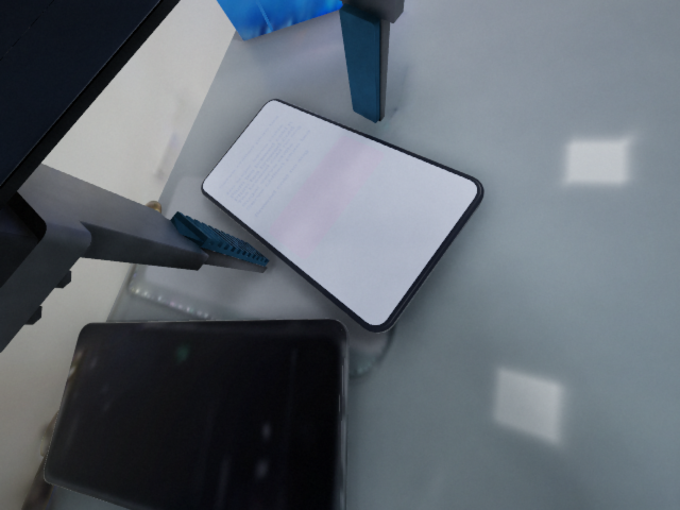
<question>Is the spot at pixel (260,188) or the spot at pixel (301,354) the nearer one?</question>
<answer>The spot at pixel (301,354).</answer>
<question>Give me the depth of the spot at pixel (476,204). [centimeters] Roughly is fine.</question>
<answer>10 cm.</answer>
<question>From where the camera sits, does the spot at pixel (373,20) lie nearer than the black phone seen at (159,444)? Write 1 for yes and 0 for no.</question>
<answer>1</answer>
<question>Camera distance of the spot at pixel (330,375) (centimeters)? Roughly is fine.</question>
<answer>10 cm.</answer>
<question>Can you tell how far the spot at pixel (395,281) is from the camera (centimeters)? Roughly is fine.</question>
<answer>11 cm.</answer>
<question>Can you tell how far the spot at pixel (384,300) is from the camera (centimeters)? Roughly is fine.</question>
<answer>10 cm.</answer>
